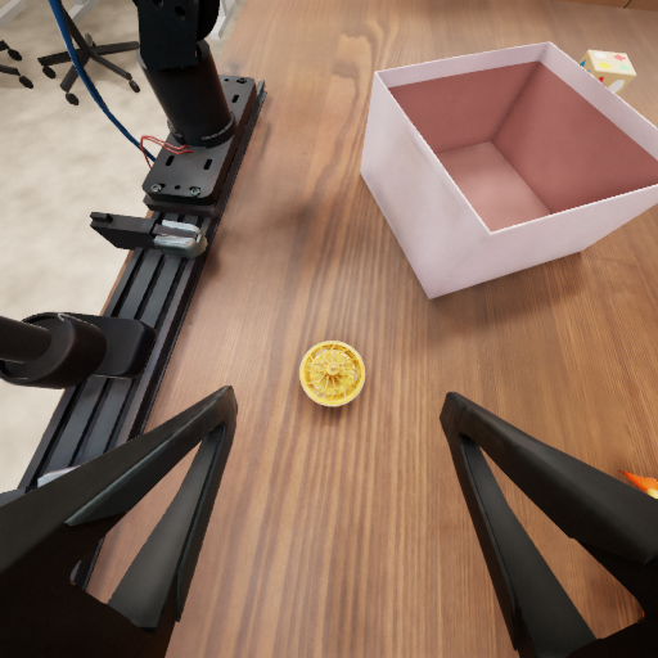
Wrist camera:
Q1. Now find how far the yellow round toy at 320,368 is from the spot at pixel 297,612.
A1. Approximately 15.8 cm

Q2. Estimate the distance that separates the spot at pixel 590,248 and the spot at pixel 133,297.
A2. Approximately 47.2 cm

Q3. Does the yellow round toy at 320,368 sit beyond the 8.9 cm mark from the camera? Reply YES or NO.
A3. YES

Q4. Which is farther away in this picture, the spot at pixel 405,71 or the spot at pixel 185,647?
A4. The spot at pixel 405,71

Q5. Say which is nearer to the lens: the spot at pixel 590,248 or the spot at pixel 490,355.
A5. The spot at pixel 490,355

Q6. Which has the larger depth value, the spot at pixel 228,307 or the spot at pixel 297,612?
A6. The spot at pixel 228,307

